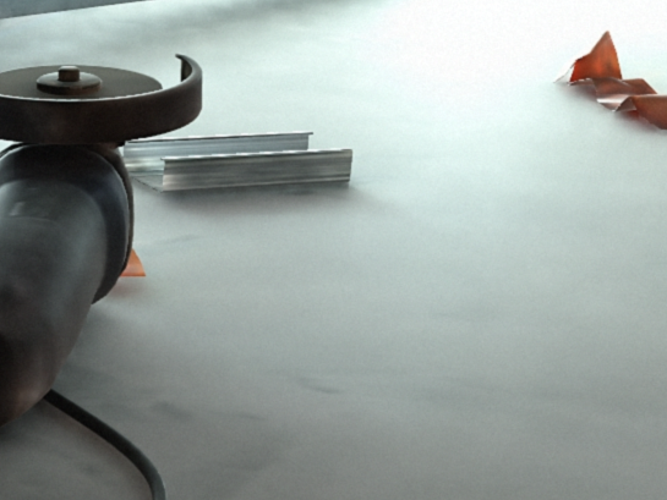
the dark grey angle grinder at (36, 285) z distance from camera ... 1.12 meters
the spot at (1, 305) z distance from camera ... 1.10 meters
the spot at (53, 191) z distance from camera ... 1.22 meters
